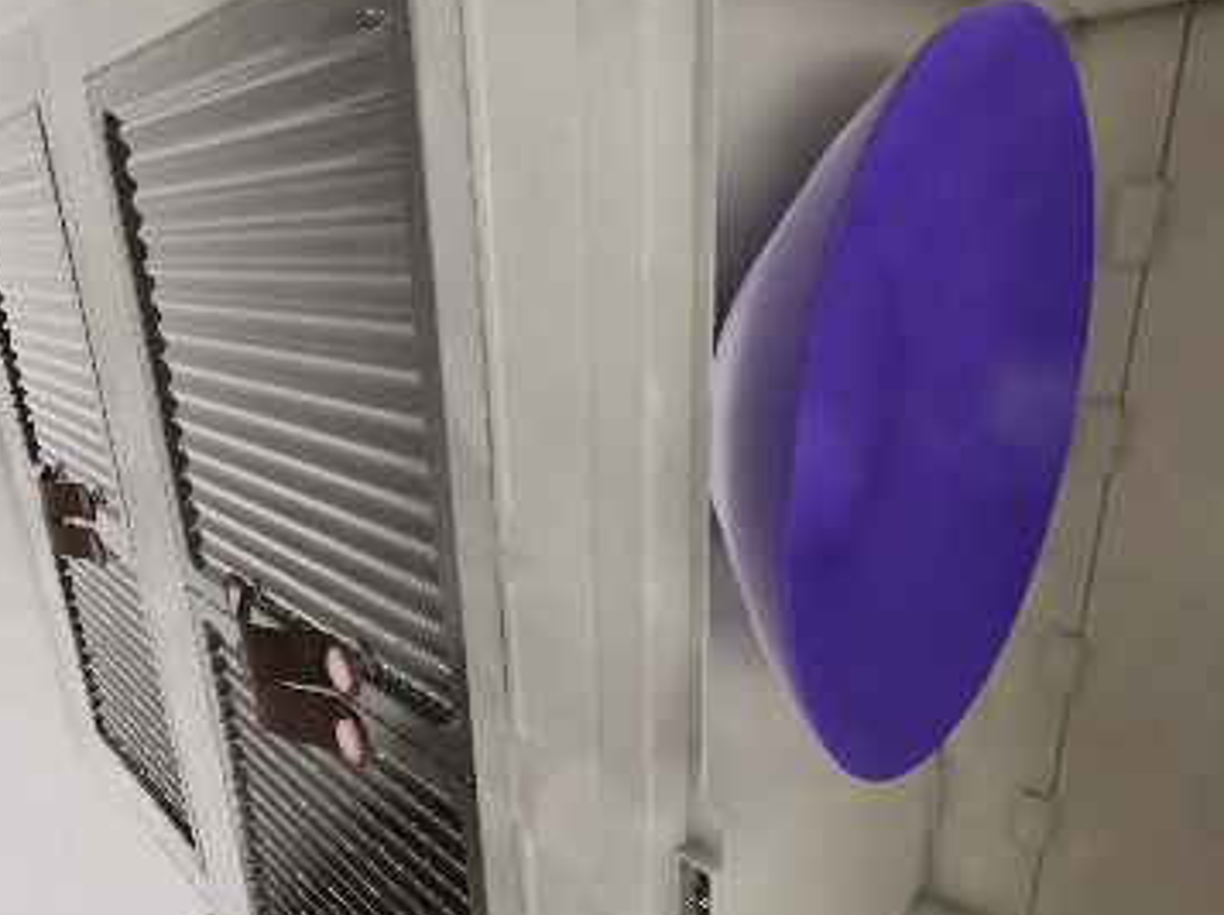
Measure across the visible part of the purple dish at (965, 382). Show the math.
Physical size ≈ 17.5 cm
Edges: (821, 753), (971, 3)
Apparent size = √((971 - 821)² + (753 - 3)²) = 765 px
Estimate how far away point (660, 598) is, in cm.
14.7
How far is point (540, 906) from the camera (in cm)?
19.7
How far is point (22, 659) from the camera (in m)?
0.561
